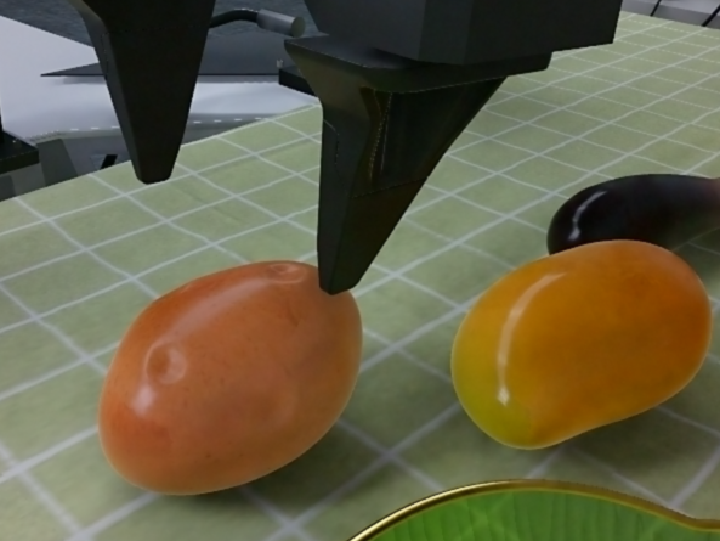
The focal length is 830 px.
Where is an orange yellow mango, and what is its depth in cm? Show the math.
Location: (614, 365)
Endpoints: (549, 255), (610, 422)
Size in the image = √((610 − 549)² + (422 − 255)²) = 178 px
Actual size ≈ 5.9 cm
Distance = focal length × actual size ÷ size in the image = 830 × 5.9 ÷ 178 = 27.5 cm
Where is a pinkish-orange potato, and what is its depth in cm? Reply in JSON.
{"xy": [177, 406], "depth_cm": 23.3}
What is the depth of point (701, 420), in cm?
30.6
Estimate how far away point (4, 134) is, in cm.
56.1
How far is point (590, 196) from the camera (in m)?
0.376
